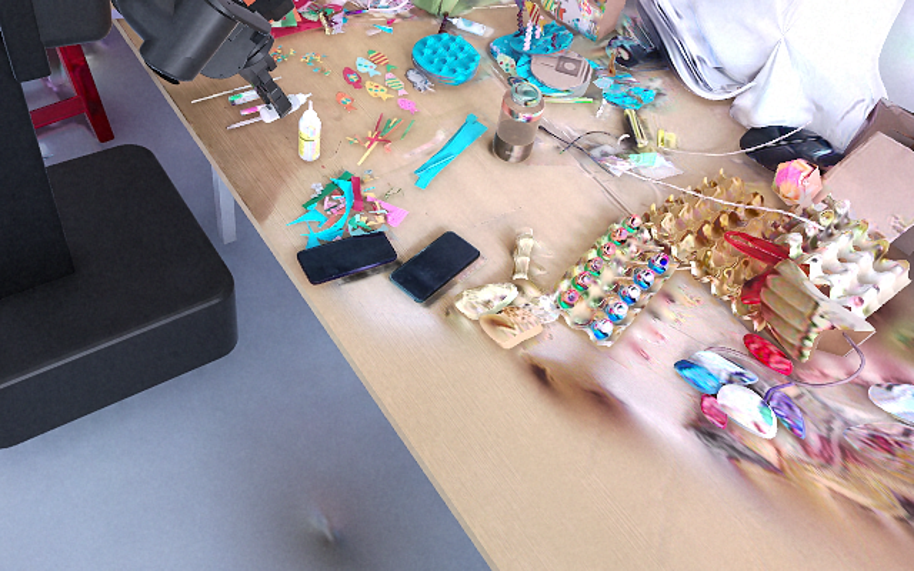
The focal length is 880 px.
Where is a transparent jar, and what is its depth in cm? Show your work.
Location: (526, 124)
Opposite edges: (508, 162), (528, 81)
Span in pixels = √((528 − 508)² + (162 − 81)²) = 83 px
Real span ≈ 16.3 cm
Distance = focal length × real span ÷ span in pixels = 880 × 16.3 ÷ 83 = 172.8 cm
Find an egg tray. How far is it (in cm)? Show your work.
Location: (627, 289)
Opposite edges: (584, 252), (641, 309)
Span in pixels = √((641 − 584)² + (309 − 252)²) = 81 px
Real span ≈ 14.5 cm
Distance = focal length × real span ÷ span in pixels = 880 × 14.5 ÷ 81 = 157.5 cm
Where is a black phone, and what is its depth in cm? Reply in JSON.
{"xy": [449, 260], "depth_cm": 154.6}
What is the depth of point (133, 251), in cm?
200.9
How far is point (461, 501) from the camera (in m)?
1.267
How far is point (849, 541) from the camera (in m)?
1.318
